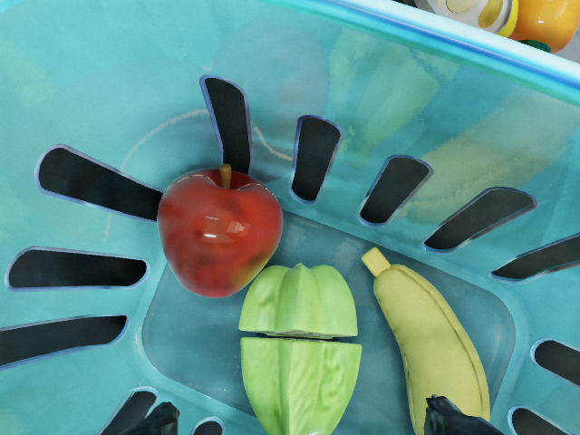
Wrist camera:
For the hand to aim right at the spot at pixel [235, 168], up or down according to its camera?
Answer: up
For the hand to aim right at the spot at pixel [478, 18], up or down according to its camera?
Answer: up
Fingertips: closer than 6 cm to the toy star fruit located at [274, 292]? (yes/no)
Answer: No
How far would the fingers have to move in a straight line to touch the toy banana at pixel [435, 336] in centimetres? Just the number.
Answer: 8.9
